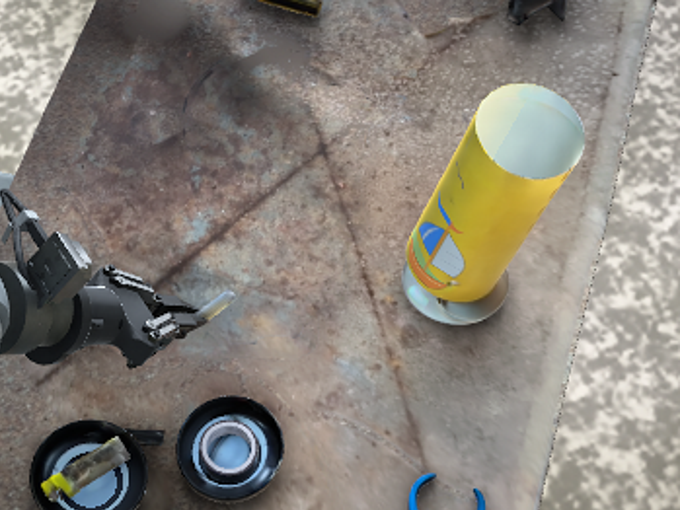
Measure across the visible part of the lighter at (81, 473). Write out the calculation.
Real size ≈ 8.1 cm
Edges: (48, 496), (123, 445)
Size in the image = sqrt((123 - 48)^2 + (496 - 445)^2) = 91 px
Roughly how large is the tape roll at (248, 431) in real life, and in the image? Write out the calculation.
Real size ≈ 5.7 cm
Edges: (228, 420), (228, 482)
Size in the image = 482 - 420 = 62 px
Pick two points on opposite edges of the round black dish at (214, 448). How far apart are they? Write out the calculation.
Real size ≈ 9.8 cm
Edges: (175, 448), (284, 448)
Size in the image = 284 - 175 = 109 px
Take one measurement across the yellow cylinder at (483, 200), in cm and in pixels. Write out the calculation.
Real size ≈ 9.1 cm
Edges: (440, 177), (533, 227)
Size in the image = sqrt((533 - 440)^2 + (227 - 177)^2) = 106 px
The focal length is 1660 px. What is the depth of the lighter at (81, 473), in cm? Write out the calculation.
Distance = focal length * real size / size in the image = 1660 * 8.1 / 91 = 147.8 cm
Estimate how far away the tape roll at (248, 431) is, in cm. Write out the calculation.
Distance = focal length * real size / size in the image = 1660 * 5.7 / 62 = 152.6 cm
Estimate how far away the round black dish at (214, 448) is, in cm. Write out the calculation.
Distance = focal length * real size / size in the image = 1660 * 9.8 / 109 = 149.2 cm
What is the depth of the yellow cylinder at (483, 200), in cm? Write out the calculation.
Distance = focal length * real size / size in the image = 1660 * 9.1 / 106 = 142.5 cm
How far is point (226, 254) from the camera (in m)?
1.617
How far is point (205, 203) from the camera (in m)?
1.648
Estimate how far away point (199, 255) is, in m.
1.618
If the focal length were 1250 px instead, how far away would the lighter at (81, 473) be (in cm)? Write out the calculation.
Distance = focal length * real size / size in the image = 1250 * 8.1 / 91 = 111.3 cm
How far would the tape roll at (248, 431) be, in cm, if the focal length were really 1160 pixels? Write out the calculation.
Distance = focal length * real size / size in the image = 1160 * 5.7 / 62 = 106.6 cm
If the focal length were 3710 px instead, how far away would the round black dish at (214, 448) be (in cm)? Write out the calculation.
Distance = focal length * real size / size in the image = 3710 * 9.8 / 109 = 333.6 cm
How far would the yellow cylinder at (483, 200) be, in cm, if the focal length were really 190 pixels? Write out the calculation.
Distance = focal length * real size / size in the image = 190 * 9.1 / 106 = 16.3 cm
